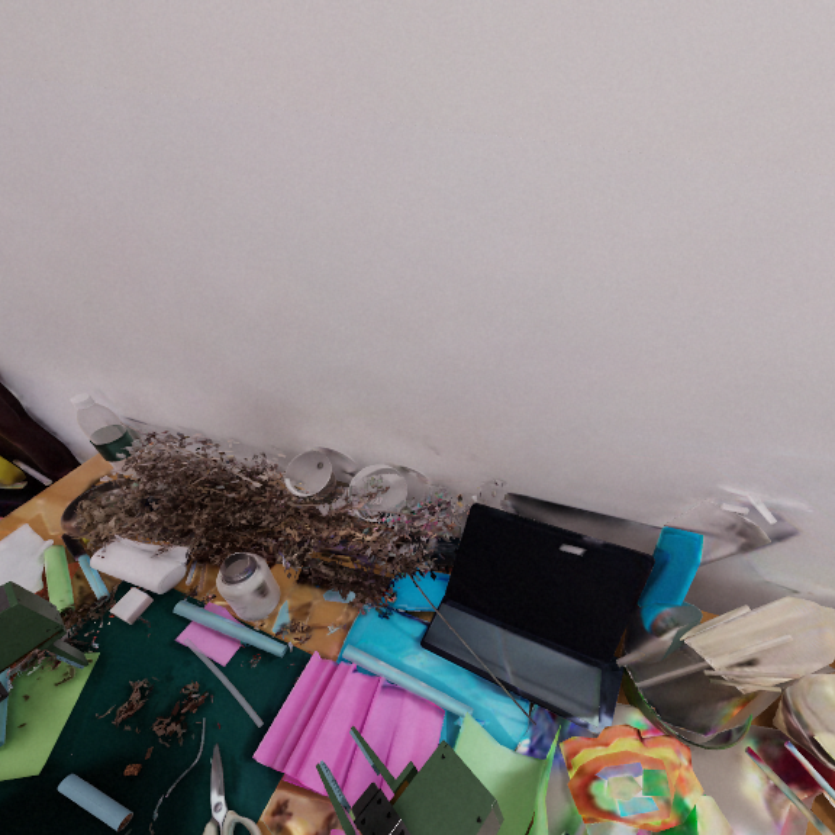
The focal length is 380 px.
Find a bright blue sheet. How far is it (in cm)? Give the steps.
Pixel: (428, 669)
Edge pixels: (351, 626), (523, 712)
Apparent span = √((523 − 351)² + (712 − 626)²) = 192 px
True span ≈ 30.6 cm
Depth = focal length × true span ÷ apparent span = 380 × 30.6 ÷ 192 = 60.6 cm
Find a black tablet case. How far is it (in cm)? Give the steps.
Pixel: (558, 616)
Edge pixels: (445, 590), (618, 643)
Apparent span = √((618 − 445)² + (643 − 590)²) = 181 px
True span ≈ 29.1 cm
Depth = focal length × true span ÷ apparent span = 380 × 29.1 ÷ 181 = 61.1 cm
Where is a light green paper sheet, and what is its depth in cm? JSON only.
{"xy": [25, 748], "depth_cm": 51.9}
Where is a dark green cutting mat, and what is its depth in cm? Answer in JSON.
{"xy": [160, 658], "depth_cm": 60.9}
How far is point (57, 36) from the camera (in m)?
0.387
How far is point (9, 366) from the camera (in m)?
0.814
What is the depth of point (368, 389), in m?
0.602
